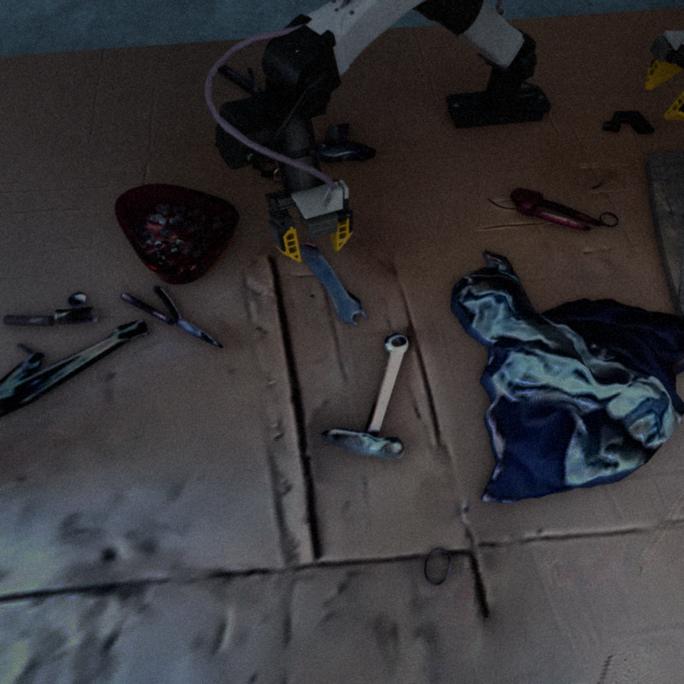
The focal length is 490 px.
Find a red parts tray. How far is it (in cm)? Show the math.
Position in the image: (167, 206)
Endpoints: (117, 220), (230, 248)
Apparent size = √((230 - 117)² + (248 - 220)²) = 116 px
True size ≈ 17.7 cm
Distance from the camera = focal length · true size / apparent size = 490 · 17.7 / 116 = 74.8 cm
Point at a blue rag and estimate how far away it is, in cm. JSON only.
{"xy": [582, 359], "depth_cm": 65.8}
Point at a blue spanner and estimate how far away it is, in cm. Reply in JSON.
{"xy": [349, 309], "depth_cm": 74.0}
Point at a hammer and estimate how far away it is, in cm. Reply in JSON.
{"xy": [373, 445], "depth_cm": 61.3}
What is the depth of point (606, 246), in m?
0.824
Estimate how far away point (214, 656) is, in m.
0.521
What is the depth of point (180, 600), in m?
0.546
